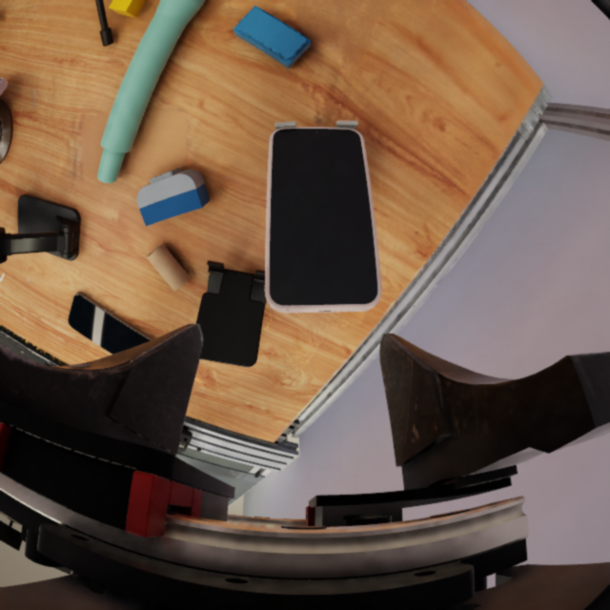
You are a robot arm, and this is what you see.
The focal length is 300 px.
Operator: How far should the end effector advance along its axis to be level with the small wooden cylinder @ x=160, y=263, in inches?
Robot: Roughly 5.3 inches.
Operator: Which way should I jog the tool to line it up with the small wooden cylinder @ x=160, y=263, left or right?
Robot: Left, as far as I can tell.
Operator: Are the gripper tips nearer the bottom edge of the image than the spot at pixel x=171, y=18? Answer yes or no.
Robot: Yes.
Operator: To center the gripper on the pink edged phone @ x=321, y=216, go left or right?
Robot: Confirmed: right.
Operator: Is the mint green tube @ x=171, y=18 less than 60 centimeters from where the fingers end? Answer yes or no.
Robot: yes
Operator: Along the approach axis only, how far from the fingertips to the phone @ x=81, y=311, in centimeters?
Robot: I'd say 11.7 centimeters.
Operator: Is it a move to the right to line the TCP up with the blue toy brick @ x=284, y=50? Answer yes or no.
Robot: no
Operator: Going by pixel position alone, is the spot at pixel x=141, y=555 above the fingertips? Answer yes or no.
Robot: No.
